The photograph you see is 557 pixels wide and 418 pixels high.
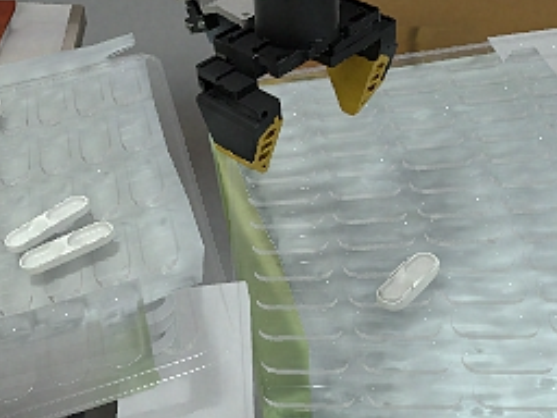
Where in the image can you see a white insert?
(38, 231)

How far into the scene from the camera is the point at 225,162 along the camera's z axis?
0.93 metres

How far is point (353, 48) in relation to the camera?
2.059ft

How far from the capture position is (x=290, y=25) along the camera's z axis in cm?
59.7

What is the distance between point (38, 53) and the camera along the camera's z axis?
1.02 meters

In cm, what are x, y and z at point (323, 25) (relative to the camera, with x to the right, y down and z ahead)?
(2.9, -12.1, 60.3)

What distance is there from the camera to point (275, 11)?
59.5 centimetres

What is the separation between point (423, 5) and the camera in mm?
1244

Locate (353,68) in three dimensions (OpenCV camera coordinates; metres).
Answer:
(0.056, -0.104, 0.680)

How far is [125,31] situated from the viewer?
7.136 feet

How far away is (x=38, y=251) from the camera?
60.7 centimetres
